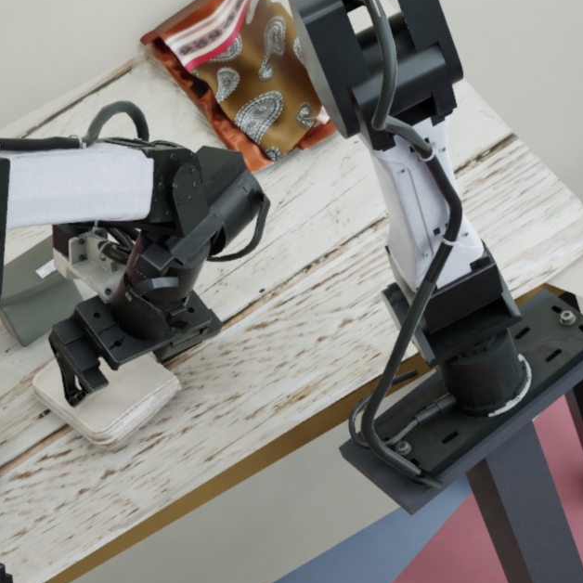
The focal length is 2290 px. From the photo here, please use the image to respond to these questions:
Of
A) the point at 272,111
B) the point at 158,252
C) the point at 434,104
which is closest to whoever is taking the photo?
the point at 434,104

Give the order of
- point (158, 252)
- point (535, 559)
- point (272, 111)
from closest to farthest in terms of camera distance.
point (158, 252) → point (535, 559) → point (272, 111)

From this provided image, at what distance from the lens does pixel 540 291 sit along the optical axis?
1901 mm

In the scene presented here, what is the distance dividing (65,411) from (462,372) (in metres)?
0.372

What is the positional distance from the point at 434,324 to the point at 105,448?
1.115ft

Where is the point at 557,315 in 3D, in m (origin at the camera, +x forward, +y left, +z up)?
(1.862, -0.217, -0.019)

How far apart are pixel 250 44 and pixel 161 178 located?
0.515 meters

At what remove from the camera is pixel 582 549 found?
7.184ft

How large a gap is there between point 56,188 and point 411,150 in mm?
262

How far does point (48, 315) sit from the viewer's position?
2060mm

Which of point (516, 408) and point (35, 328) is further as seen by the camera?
point (35, 328)

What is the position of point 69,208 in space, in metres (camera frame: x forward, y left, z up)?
(1.677, 0.162, 0.061)

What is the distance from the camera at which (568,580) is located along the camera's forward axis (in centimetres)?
198.2

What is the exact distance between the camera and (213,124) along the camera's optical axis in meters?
2.202

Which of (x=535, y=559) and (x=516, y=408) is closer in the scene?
(x=516, y=408)

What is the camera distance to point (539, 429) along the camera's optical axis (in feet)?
7.435

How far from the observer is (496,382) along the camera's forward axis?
1.789 m

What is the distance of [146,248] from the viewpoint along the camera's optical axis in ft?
5.877

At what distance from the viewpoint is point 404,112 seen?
158.6 centimetres

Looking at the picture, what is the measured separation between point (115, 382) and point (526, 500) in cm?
36.5

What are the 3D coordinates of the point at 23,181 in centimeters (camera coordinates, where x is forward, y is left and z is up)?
(162.4, 18.9, 7.8)

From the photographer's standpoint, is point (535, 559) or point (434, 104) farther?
point (535, 559)
